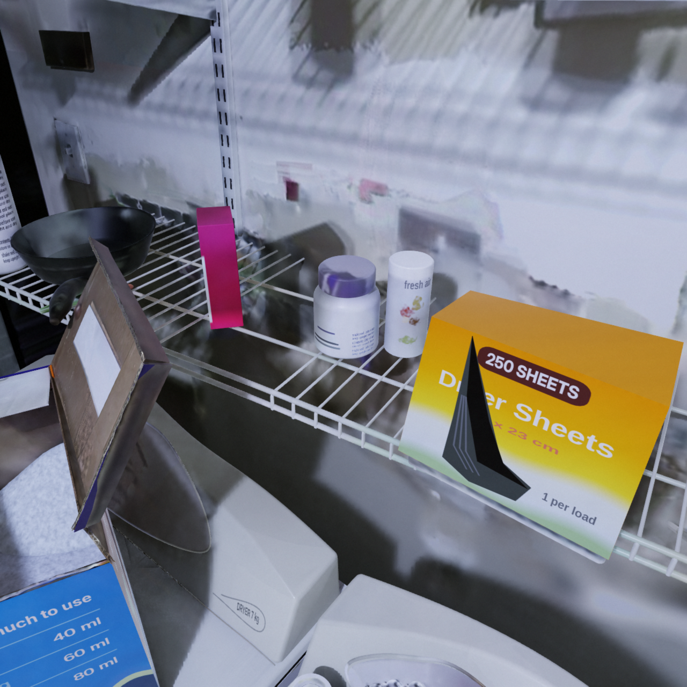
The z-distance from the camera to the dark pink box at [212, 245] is 67cm.
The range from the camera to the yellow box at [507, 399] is 42cm.
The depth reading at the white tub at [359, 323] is 64cm.
